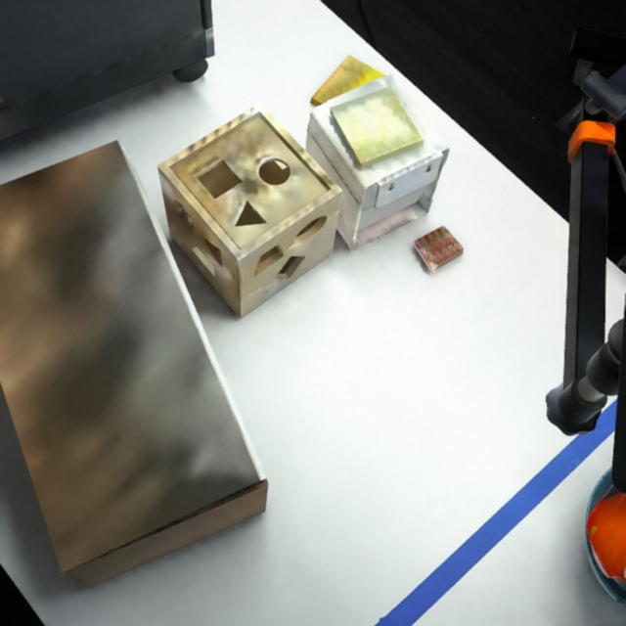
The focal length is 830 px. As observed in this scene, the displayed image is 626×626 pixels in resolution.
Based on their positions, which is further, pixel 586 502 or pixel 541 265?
pixel 541 265

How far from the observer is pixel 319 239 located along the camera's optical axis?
3.097 ft

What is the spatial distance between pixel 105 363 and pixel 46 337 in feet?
0.211

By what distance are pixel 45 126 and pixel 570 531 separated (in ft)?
2.610

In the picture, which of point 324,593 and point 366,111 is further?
point 366,111

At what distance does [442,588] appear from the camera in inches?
33.70

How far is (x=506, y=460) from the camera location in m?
0.917

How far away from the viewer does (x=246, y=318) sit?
3.179ft

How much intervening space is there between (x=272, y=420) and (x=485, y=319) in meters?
0.281

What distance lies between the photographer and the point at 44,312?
811mm

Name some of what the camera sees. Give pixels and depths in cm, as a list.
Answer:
- cardboard box [160, 469]: 75.0 cm
- wooden shape sorter cube [303, 245]: 92.6 cm

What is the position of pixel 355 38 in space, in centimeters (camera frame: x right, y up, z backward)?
(5.9, 38.1, -115.7)

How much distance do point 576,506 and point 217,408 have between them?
1.356 ft

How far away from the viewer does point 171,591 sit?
0.838m

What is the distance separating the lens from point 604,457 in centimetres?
92.6

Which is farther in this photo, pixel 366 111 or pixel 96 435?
pixel 366 111

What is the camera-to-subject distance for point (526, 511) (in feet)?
2.936

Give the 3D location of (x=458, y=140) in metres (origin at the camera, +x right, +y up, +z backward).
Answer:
(0.191, 0.227, -1.095)
